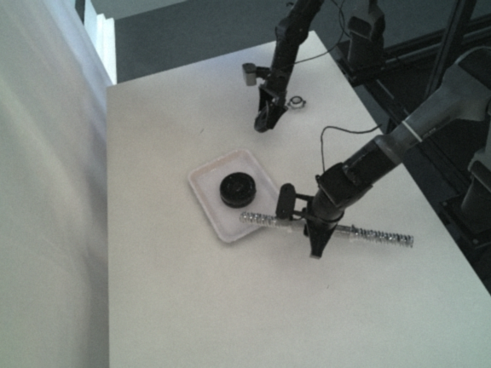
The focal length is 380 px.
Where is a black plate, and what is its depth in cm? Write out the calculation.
Pixel: (247, 187)
Edges: (220, 192), (255, 183)
Size in the image = √((255 − 220)² + (192 − 183)²) = 36 px
True size ≈ 9.5 cm
Distance from the camera = focal length × true size / size in the image = 380 × 9.5 / 36 = 100.3 cm
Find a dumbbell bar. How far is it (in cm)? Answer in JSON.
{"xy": [385, 239], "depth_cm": 76.1}
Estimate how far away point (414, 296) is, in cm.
78.4
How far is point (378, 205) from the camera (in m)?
0.923
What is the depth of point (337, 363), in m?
0.734
